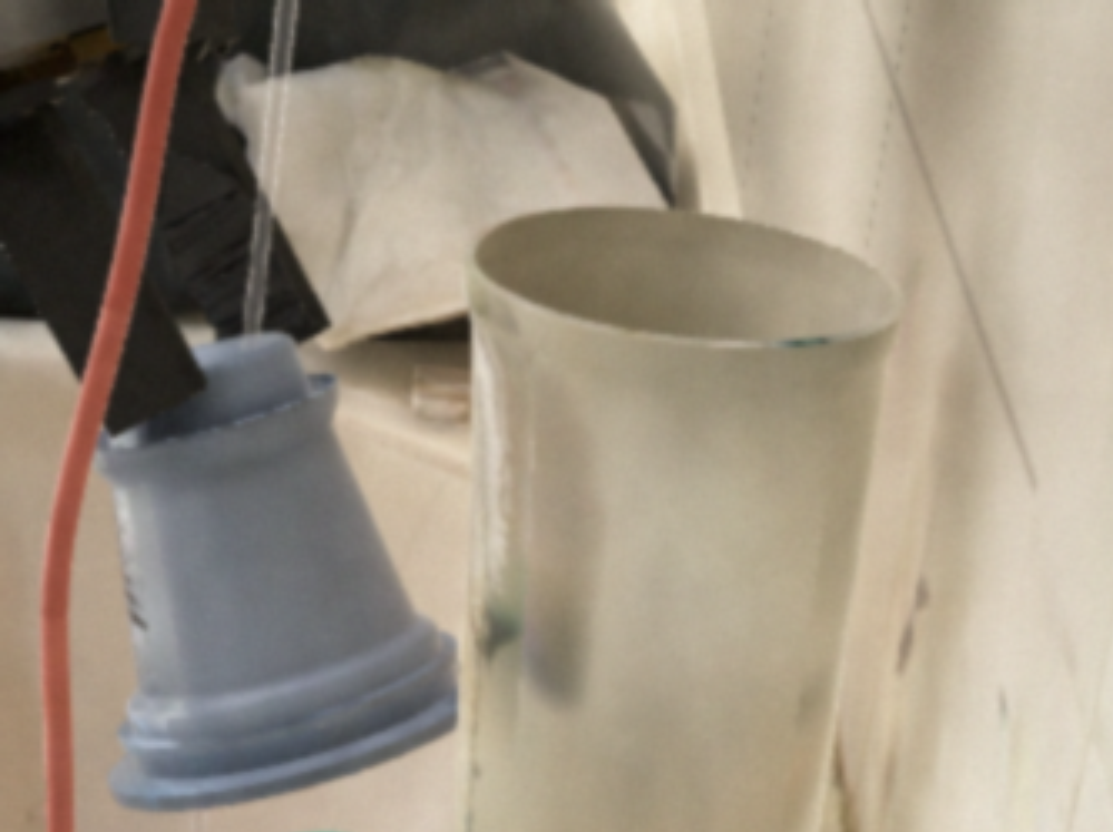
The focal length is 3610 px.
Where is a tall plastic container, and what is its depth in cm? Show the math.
Position in the image: (626, 342)
Opposite edges: (461, 624), (842, 678)
Apparent size = sqrt((842 - 461)**2 + (678 - 624)**2) = 385 px
Actual size ~ 8.1 cm
Distance = focal length * actual size / apparent size = 3610 * 8.1 / 385 = 76.0 cm
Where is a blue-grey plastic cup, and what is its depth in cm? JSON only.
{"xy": [222, 536], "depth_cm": 90.9}
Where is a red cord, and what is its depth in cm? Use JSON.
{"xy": [172, 41], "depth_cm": 53.0}
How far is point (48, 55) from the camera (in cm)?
91.4
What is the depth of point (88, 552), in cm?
117.6
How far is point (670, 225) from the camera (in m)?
0.784
